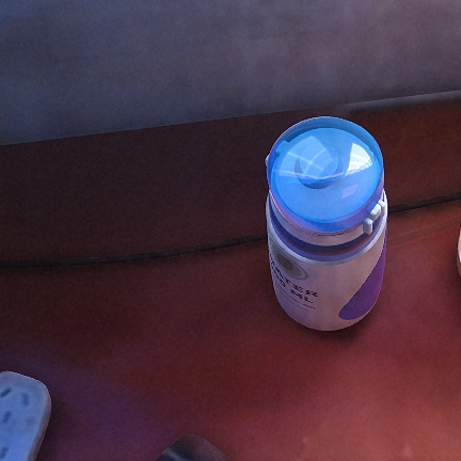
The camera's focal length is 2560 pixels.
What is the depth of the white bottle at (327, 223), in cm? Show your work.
Actual span ≈ 7.0 cm
Opposite edges: (266, 223), (387, 223)
Span in pixels = 387 - 266 = 121 px
Depth = focal length × actual span / span in pixels = 2560 × 7.0 / 121 = 148.1 cm
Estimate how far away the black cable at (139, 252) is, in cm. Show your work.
Actual span ≈ 16.4 cm
Opposite edges: (6, 267), (264, 239)
Span in pixels = √((264 - 6)² + (267 - 239)²) = 260 px
Depth = focal length × actual span / span in pixels = 2560 × 16.4 / 260 = 161.5 cm
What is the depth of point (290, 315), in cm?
160.6
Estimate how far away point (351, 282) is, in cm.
152.7
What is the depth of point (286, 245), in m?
1.491
